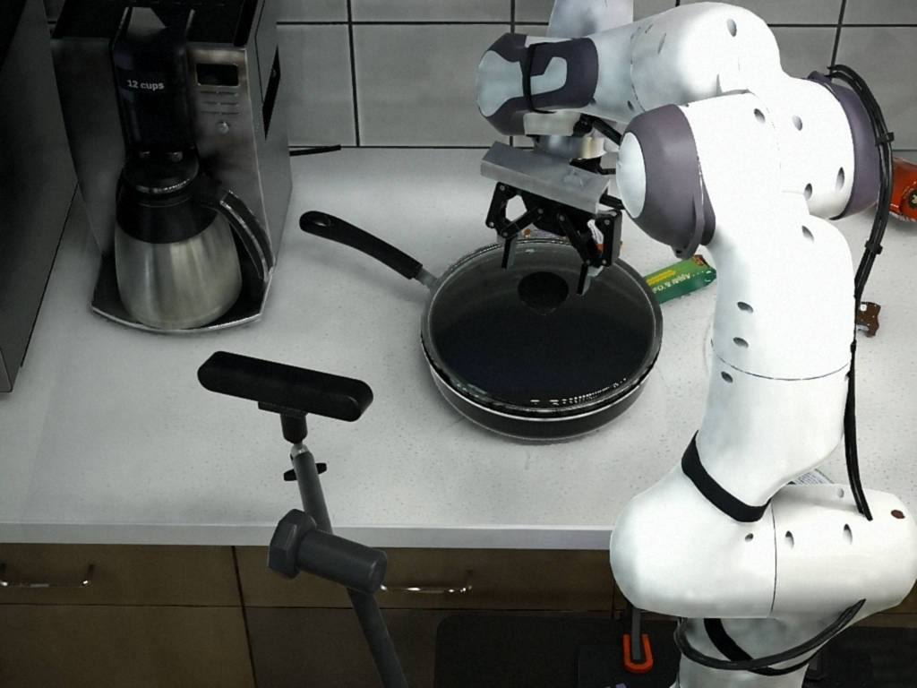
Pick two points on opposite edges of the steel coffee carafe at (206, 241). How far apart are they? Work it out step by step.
True size ≈ 18.2 cm
Opposite edges: (115, 254), (265, 233)
Size in pixels = sqrt((265 - 115)^2 + (254 - 233)^2) = 151 px
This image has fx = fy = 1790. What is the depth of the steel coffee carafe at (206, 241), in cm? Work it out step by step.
Depth = focal length * true size / size in pixels = 1790 * 18.2 / 151 = 215.7 cm
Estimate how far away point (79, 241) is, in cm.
224.8
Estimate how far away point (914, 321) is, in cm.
214.1
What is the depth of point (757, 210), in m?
1.361
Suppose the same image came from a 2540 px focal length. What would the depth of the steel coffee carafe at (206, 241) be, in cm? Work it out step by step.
Depth = focal length * true size / size in pixels = 2540 * 18.2 / 151 = 306.1 cm
